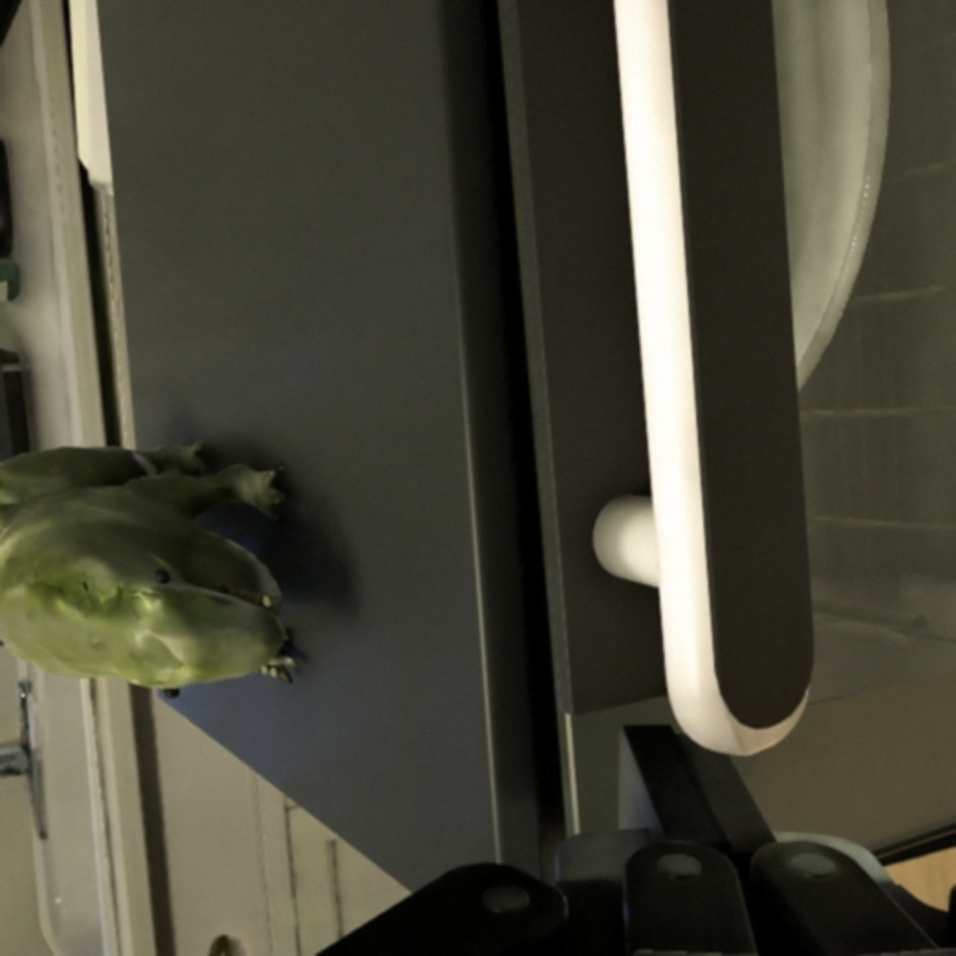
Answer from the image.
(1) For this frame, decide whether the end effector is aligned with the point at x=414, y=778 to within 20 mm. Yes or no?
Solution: no
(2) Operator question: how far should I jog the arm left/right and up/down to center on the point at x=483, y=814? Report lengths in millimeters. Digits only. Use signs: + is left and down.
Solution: [26, 9]
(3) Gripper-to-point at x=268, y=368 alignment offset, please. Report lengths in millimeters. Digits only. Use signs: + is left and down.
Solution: [70, -55]
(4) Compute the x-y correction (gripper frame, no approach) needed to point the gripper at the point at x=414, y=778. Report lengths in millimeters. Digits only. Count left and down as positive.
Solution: [38, 12]
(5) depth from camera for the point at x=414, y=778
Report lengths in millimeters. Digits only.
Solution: 198
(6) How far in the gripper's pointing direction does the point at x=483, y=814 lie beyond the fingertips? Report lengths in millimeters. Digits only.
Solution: 13
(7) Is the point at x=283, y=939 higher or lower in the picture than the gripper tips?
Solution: lower
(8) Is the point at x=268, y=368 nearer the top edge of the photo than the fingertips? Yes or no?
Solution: yes
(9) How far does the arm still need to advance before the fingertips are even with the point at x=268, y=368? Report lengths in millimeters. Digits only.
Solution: 89
